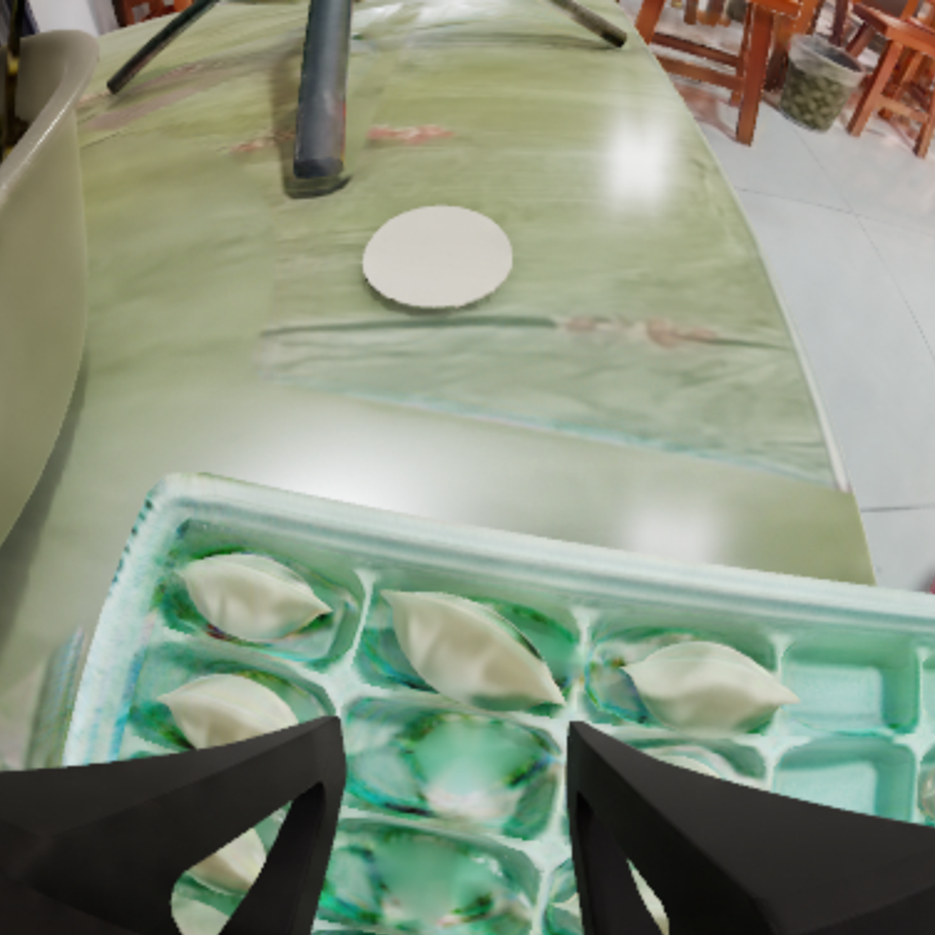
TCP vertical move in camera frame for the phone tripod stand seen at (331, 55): up
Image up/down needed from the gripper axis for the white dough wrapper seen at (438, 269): up
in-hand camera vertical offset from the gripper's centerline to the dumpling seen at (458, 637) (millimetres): up 6
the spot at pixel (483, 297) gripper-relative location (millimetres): right 3, up 109, forward 135
